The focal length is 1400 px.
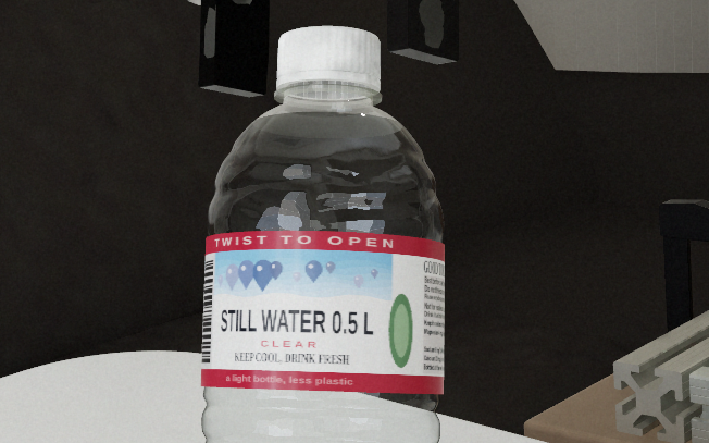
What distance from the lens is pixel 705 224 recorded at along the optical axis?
88.8 centimetres

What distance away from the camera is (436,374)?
363 millimetres

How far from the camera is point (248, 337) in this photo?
0.349 m

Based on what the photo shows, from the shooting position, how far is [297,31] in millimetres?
374

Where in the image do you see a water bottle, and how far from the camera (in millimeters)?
(343, 370), 344 millimeters

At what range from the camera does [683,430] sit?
28.02 inches

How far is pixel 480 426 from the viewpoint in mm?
636

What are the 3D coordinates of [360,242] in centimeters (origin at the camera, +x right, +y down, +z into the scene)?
(0.1, 0.5, 34.8)

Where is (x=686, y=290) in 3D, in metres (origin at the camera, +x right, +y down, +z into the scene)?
(0.211, 0.043, 0.912)

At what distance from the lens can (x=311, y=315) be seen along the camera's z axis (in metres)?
0.345

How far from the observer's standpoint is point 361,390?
1.130ft
